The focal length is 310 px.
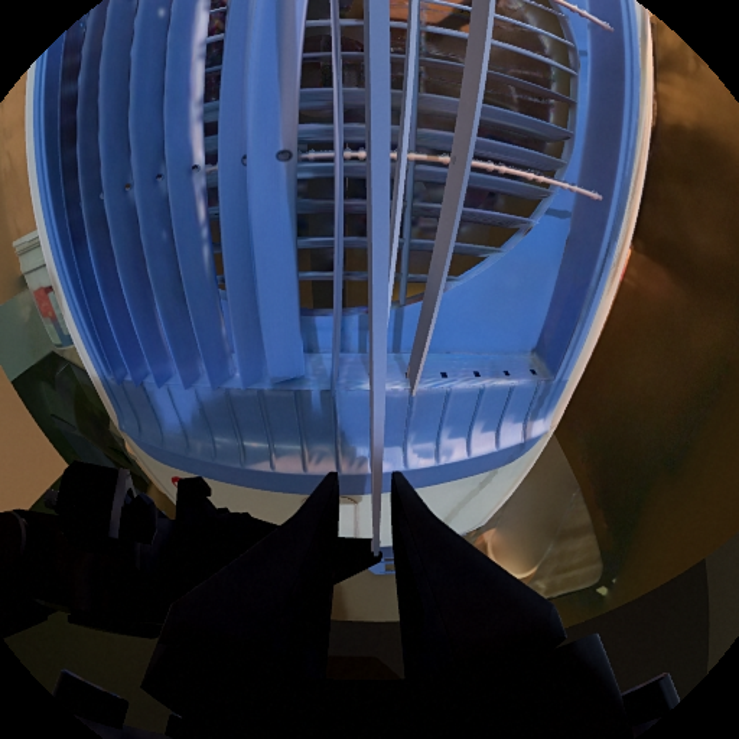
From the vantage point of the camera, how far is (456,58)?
29.1 cm

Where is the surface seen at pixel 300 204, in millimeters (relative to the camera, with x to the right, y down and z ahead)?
(-50, -120, 202)

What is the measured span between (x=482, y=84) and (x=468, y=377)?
0.21 meters

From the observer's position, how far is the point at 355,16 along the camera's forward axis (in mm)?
246

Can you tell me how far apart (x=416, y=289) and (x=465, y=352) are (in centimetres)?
28.5

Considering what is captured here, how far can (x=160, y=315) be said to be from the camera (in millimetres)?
182

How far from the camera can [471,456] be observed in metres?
0.27

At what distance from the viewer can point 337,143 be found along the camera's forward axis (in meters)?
0.12

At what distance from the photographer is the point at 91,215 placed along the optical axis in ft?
0.45

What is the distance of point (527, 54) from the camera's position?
0.12 metres

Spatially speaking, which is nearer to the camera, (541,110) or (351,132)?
(351,132)

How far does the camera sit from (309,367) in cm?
25.7

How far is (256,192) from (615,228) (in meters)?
0.25

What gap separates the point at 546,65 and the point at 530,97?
0.190 ft

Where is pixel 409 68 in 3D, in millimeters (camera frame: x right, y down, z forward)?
(16, -125, 87)

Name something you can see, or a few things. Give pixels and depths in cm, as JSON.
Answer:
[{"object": "louver strip", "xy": [404, 142], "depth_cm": 11.2}]

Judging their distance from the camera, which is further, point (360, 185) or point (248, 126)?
point (360, 185)

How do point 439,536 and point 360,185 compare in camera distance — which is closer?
point 439,536
